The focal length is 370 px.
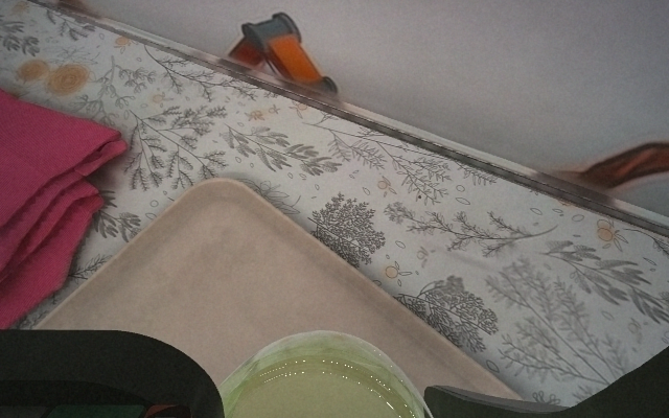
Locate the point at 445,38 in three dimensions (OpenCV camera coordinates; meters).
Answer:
(0.077, -0.119, 0.256)

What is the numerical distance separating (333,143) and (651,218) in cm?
26.4

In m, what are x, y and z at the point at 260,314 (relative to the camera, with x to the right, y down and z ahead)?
(-0.051, 0.073, 0.255)

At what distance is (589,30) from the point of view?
0.696 ft

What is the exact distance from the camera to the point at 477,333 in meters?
0.250

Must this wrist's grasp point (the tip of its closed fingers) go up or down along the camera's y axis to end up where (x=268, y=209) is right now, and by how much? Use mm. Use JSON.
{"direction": "up", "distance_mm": 55}

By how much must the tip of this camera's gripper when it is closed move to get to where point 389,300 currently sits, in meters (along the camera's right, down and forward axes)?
(0.042, 0.005, 0.123)

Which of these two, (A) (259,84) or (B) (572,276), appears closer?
(B) (572,276)

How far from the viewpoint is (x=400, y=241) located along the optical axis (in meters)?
0.279

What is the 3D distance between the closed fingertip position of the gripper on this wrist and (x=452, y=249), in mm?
181

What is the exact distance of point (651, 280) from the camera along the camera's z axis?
0.863 feet

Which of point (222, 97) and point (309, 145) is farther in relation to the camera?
point (222, 97)

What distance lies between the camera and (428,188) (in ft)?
0.979

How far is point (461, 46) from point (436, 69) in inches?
1.11

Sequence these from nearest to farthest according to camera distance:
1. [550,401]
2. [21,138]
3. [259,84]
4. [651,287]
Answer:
[550,401]
[651,287]
[21,138]
[259,84]

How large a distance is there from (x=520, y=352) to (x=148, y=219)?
11.29 inches

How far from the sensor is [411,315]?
240mm

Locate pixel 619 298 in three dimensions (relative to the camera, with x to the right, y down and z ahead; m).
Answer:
(0.199, 0.063, 0.258)

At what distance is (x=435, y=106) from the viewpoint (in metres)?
0.314

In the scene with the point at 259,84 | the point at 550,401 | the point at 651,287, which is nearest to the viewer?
the point at 550,401

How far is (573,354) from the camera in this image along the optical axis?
0.243m

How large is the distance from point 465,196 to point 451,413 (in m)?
0.219

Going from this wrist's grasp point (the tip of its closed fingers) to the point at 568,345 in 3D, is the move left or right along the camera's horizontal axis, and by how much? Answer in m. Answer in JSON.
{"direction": "right", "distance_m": 0.161}

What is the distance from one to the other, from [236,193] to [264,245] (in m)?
0.049

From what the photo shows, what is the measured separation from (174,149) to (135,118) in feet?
0.179

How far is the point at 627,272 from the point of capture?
0.872ft

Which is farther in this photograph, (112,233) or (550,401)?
(112,233)
